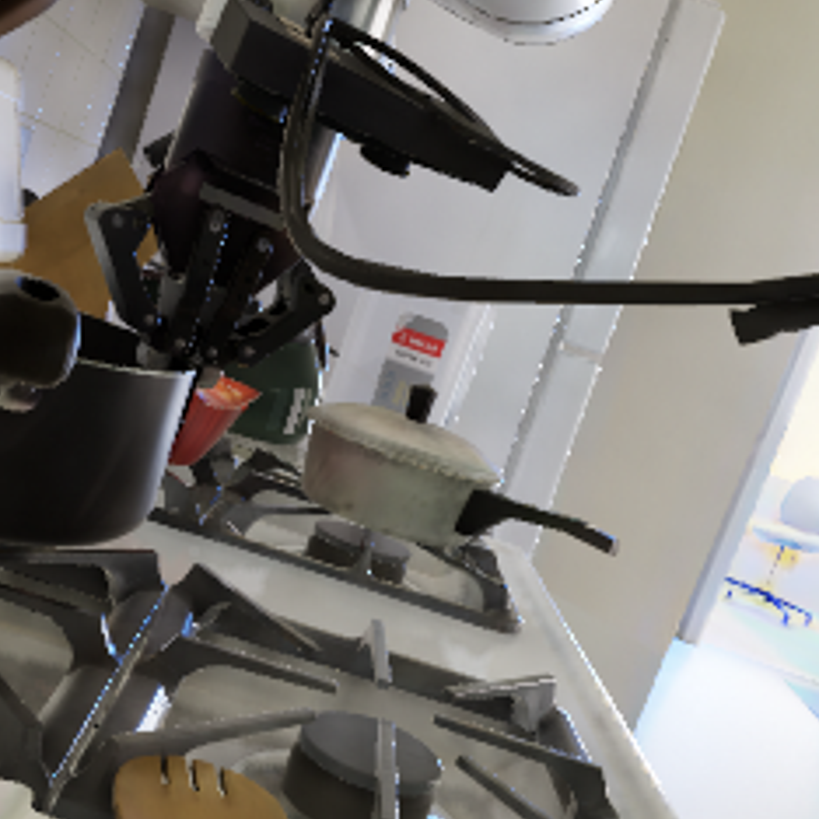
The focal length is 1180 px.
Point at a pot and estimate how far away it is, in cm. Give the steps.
Position in the image: (411, 505)
Edges: (443, 545), (466, 476)
Span in the image = sqrt((466 - 443)^2 + (545 - 476)^2) = 73 px
Actual span ≈ 5.5 cm
Distance = focal length * actual span / span in the image = 1180 * 5.5 / 73 = 88.9 cm
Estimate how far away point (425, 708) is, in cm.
64.3
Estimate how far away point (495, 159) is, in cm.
51.2
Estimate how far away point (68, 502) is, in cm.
47.9
